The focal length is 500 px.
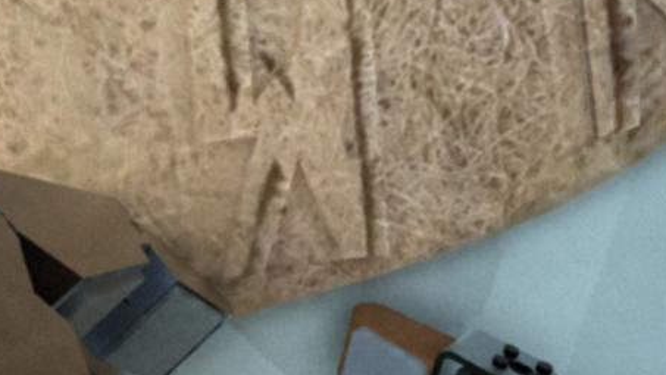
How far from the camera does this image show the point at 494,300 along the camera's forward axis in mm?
166

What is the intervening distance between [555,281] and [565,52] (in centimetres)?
7.2

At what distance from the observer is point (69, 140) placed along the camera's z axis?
0.135 meters

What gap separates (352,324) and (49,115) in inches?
4.22

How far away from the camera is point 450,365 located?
0.459ft

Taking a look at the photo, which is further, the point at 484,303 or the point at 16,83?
the point at 484,303

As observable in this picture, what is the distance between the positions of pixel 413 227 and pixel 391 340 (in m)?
0.034

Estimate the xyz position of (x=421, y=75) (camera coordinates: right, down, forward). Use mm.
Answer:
(24, -31, 141)

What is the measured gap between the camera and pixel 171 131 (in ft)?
0.449

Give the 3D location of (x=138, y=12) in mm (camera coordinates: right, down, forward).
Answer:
(-52, -47, 128)

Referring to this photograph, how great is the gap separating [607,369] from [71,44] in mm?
198

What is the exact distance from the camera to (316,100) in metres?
0.137

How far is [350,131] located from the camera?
0.459 feet

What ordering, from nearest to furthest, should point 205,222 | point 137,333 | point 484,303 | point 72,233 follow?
point 72,233 → point 137,333 → point 205,222 → point 484,303

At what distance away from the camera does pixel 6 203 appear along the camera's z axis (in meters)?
0.069

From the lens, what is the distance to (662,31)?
142 millimetres

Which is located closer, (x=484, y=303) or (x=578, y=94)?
(x=578, y=94)

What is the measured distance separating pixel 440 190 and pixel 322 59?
0.170 feet

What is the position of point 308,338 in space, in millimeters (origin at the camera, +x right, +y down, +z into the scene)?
(-9, 51, 164)

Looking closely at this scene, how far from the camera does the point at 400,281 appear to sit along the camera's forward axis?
0.162 meters

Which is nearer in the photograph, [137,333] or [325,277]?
[137,333]

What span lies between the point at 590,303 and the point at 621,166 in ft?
0.155

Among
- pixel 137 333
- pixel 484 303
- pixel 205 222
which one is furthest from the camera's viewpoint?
pixel 484 303
